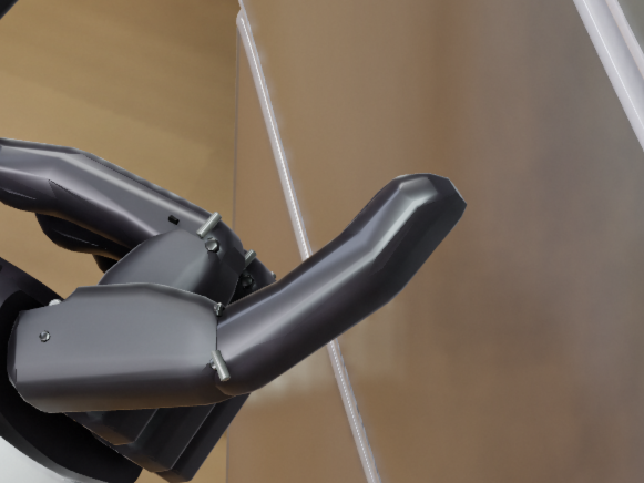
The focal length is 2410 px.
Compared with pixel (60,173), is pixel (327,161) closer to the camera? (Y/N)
N.
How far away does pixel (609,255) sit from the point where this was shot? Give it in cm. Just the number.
53.5
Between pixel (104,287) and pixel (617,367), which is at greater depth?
pixel (617,367)
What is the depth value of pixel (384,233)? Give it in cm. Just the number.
45.2
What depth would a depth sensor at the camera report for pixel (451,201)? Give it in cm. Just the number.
45.5
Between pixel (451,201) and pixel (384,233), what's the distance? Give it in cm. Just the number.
1.4
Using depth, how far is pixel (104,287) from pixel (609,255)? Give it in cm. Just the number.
12.5
